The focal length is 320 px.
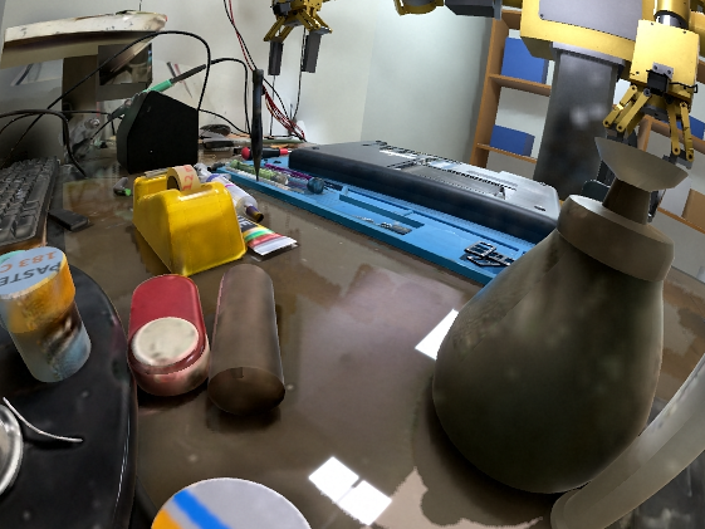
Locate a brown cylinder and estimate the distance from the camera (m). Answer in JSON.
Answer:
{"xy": [249, 316], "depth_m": 0.107}

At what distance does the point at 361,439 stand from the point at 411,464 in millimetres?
18

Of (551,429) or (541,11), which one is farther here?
(541,11)

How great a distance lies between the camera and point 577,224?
69mm

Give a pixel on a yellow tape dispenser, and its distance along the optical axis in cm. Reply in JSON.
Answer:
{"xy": [177, 206], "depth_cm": 15.1}

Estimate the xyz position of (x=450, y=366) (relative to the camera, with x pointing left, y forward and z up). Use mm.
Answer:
(-30, 94, -32)

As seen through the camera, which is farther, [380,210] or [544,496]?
[380,210]

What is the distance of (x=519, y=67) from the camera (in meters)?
1.534

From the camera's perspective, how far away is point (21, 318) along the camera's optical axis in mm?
58

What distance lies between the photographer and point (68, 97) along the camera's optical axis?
0.343m

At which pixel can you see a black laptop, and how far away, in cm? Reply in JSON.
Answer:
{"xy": [419, 181], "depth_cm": 31.1}

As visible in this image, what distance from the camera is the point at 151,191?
198 mm

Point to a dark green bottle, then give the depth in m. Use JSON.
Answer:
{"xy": [552, 329], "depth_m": 0.068}

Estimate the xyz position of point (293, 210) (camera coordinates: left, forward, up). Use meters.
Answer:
(0.052, 0.275, 0.047)

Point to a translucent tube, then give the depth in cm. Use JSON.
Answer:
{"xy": [635, 471], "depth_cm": 4.3}

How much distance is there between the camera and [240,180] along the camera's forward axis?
328 millimetres

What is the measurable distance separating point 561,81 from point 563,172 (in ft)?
0.653

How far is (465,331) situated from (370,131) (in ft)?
4.206

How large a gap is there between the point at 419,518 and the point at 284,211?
0.244 meters

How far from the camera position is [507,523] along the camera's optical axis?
0.065 m

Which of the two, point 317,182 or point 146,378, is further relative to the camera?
point 317,182

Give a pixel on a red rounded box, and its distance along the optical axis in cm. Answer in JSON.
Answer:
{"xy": [162, 334], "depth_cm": 9.9}

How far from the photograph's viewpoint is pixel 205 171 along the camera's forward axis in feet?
1.035
